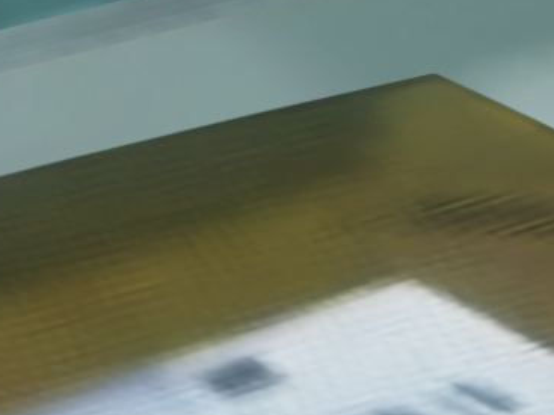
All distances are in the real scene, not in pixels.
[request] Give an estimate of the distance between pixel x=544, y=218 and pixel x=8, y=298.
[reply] around 72 millimetres
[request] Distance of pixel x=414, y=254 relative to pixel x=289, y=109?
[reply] around 46 millimetres
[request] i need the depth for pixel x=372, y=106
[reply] around 491 millimetres
